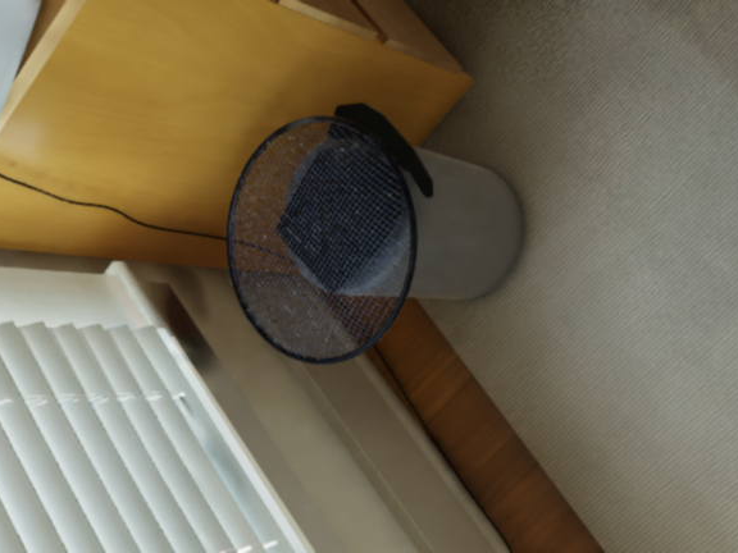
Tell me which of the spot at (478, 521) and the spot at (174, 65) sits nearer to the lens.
the spot at (174, 65)
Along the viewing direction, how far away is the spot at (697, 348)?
1.54 m
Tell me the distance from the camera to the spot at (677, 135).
1.57 m
